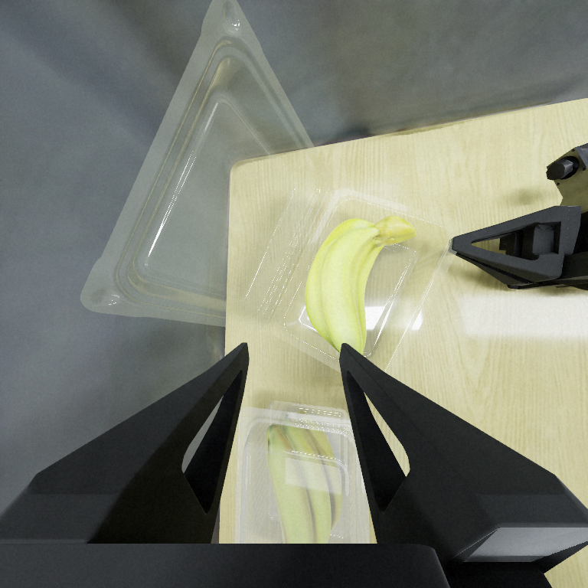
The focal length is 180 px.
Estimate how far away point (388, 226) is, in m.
0.206
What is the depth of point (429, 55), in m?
0.185
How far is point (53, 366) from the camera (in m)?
0.159
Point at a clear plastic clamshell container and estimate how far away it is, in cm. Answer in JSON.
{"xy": [232, 259], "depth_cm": 20.1}
